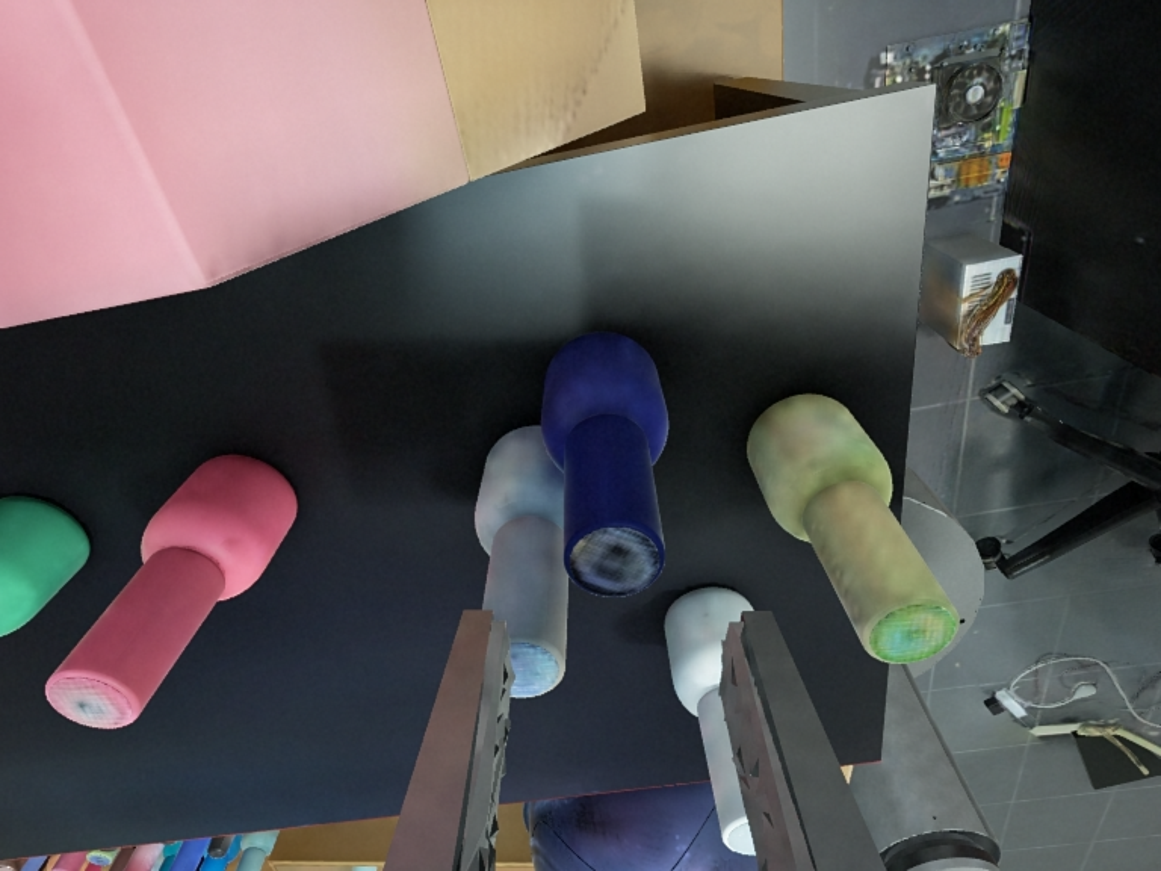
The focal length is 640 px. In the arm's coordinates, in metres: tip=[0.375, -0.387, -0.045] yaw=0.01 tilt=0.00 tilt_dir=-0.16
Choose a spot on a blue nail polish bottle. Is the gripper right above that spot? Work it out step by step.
Blue nail polish bottle: at (631, 393)
Spot straight below the gripper: (610, 563)
Error right in the picture ~ 0.006 m
Error up in the picture ~ 0.012 m
Picture right, in the arm's axes = (cos(yaw), sin(yaw)) = (cos(0.01), sin(0.01)) = (1.000, 0.010)
Picture up, in the arm's axes = (-sin(yaw), cos(yaw)) = (-0.010, 1.000)
Move = error right * picture right + error up * picture up = 0.006 * (1.000, 0.010) + 0.012 * (-0.010, 1.000) = (0.006, 0.012) m
New position = tip + move = (0.375, -0.387) + (0.006, 0.012) = (0.381, -0.375) m
Distance to move = sqrt(0.006**2 + 0.012**2) = 0.013 m
Lined up (within 0.02 m)? 0.013 < 0.02, so yes
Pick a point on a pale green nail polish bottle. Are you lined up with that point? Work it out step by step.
Pale green nail polish bottle: at (818, 443)
Spot straight below the gripper: (610, 563)
Error right in the picture ~ 0.054 m
Error up in the picture ~ -0.005 m, ignoring height (the point only appears above the landing spot because of the viewpoint)
Picture right, in the arm's axes = (cos(yaw), sin(yaw)) = (cos(0.01), sin(0.01)) = (1.000, 0.010)
Picture up, in the arm's axes = (-sin(yaw), cos(yaw)) = (-0.010, 1.000)
Move = error right * picture right + error up * picture up = 0.054 * (1.000, 0.010) + (-0.005) * (-0.010, 1.000) = (0.054, -0.004) m
New position = tip + move = (0.375, -0.387) + (0.054, -0.004) = (0.429, -0.391) m
Distance to move = sqrt(0.054**2 + (-0.004)**2) = 0.054 m
Lined up (within 0.02 m)? 0.054 >= 0.02, so no
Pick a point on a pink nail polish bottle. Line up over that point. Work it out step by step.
Pink nail polish bottle: at (209, 511)
Spot straight below the gripper: (610, 563)
Error right in the picture ~ -0.103 m
Error up in the picture ~ -0.024 m, ignoring height (the point only appears above the landing spot because of the viewpoint)
Picture right, in the arm's axes = (cos(yaw), sin(yaw)) = (cos(0.01), sin(0.01)) = (1.000, 0.010)
Picture up, in the arm's axes = (-sin(yaw), cos(yaw)) = (-0.010, 1.000)
Move = error right * picture right + error up * picture up = -0.103 * (1.000, 0.010) + (-0.024) * (-0.010, 1.000) = (-0.103, -0.025) m
New position = tip + move = (0.375, -0.387) + (-0.103, -0.025) = (0.272, -0.412) m
Distance to move = sqrt((-0.103)**2 + (-0.025)**2) = 0.106 m
Lined up before moving (within 0.02 m)? 0.106 >= 0.02, so no
